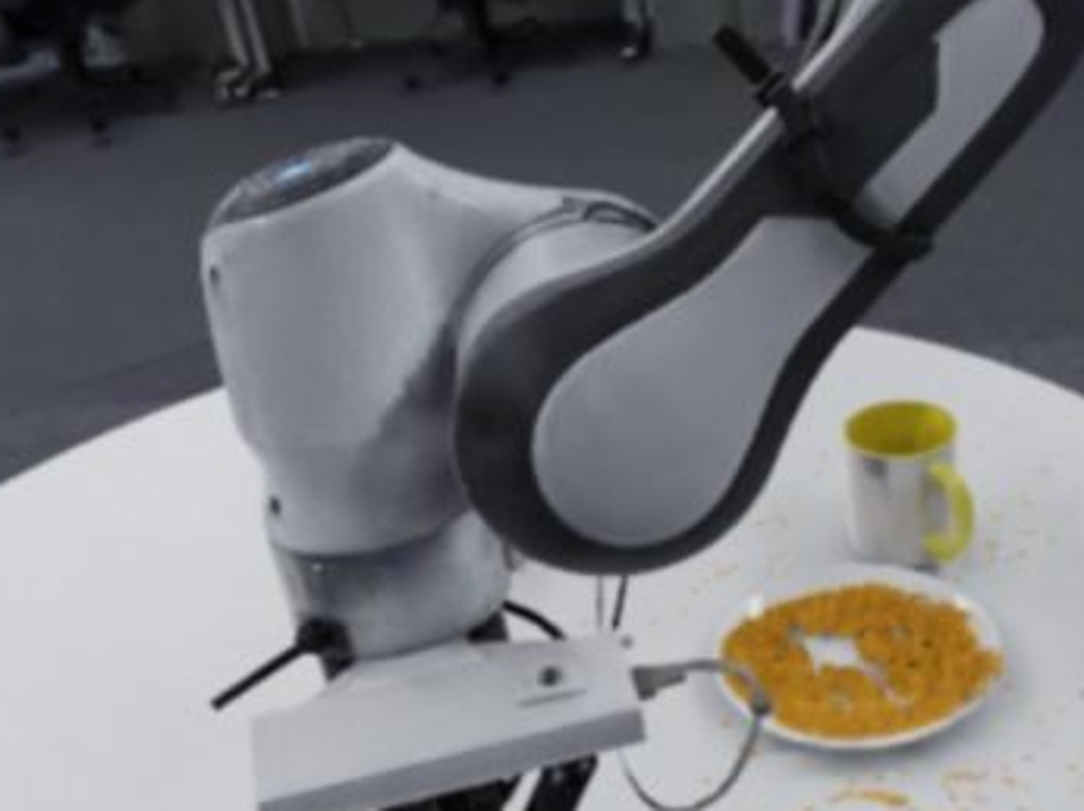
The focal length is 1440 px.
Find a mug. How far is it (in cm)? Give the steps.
Position in the image: (909, 473)
Endpoints: (902, 399), (914, 565)
Size in pixels = sqrt((914 - 902)^2 + (565 - 399)^2) = 166 px
Actual size: about 12.5 cm
Depth = focal length * actual size / size in pixels = 1440 * 12.5 / 166 = 108.4 cm
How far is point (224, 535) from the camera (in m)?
1.218
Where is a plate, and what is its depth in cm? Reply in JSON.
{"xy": [978, 617], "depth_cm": 97.6}
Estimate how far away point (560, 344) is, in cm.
41.8
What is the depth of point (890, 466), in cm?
101.9
